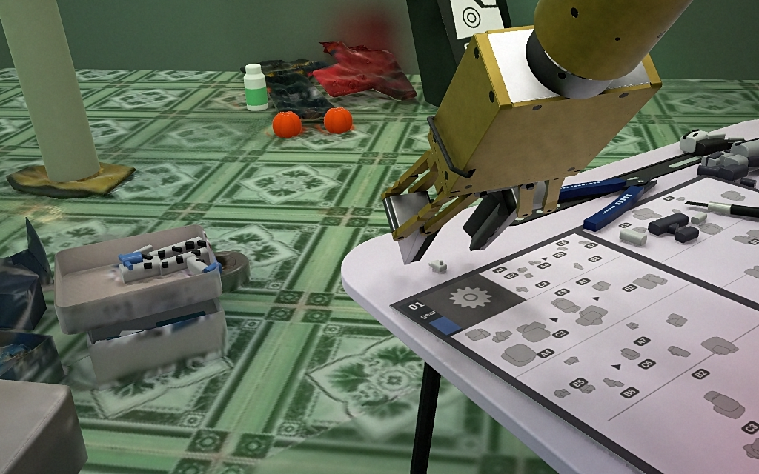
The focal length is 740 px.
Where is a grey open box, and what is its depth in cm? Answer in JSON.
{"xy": [104, 292], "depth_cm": 97.2}
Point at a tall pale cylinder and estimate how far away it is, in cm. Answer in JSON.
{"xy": [41, 85], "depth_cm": 140.1}
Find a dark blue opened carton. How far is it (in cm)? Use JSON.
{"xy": [14, 288], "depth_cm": 101.5}
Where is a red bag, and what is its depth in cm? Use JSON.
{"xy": [380, 72], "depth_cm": 205.1}
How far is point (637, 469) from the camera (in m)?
0.363
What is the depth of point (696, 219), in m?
0.599
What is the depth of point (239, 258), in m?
1.129
